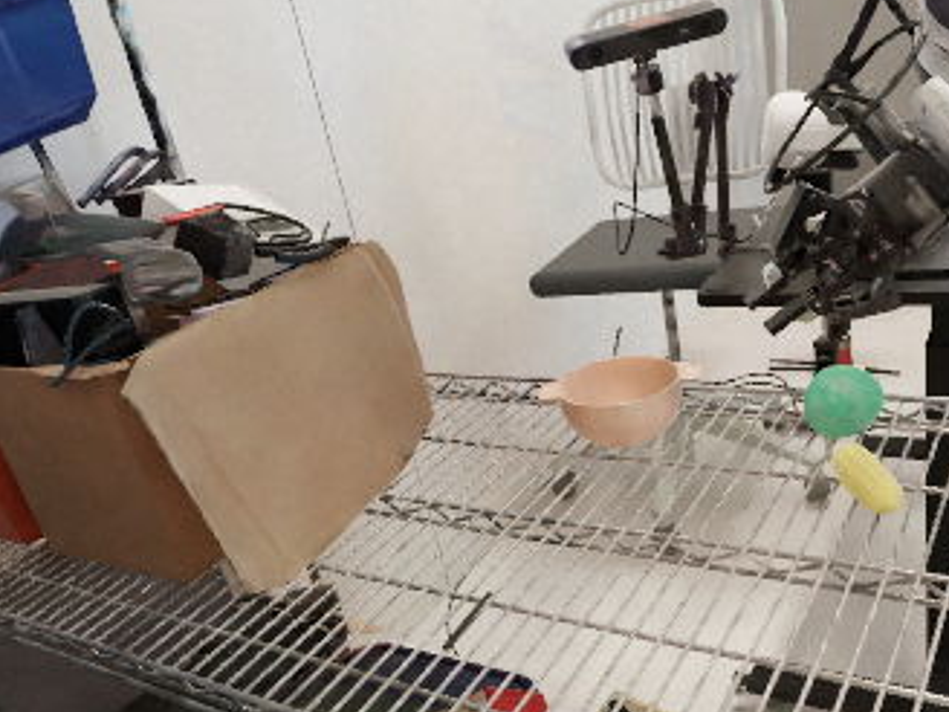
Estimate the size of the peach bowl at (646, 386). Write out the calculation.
Actual span ≈ 13.0 cm
Edge pixels: (541, 402), (679, 402)
Span in pixels = 679 − 541 = 138 px
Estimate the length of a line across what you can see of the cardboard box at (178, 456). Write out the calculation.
Actual span ≈ 40.7 cm
Edge pixels: (29, 504), (426, 379)
Span in pixels = √((426 − 29)² + (504 − 379)²) = 416 px
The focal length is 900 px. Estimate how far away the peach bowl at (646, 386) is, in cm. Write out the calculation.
Distance = focal length × actual span ÷ span in pixels = 900 × 13.0 ÷ 138 = 84.8 cm
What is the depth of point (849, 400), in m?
0.76
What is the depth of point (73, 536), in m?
0.87
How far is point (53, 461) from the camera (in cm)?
81.7
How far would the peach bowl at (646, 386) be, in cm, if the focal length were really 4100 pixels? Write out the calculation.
Distance = focal length × actual span ÷ span in pixels = 4100 × 13.0 ÷ 138 = 386.2 cm
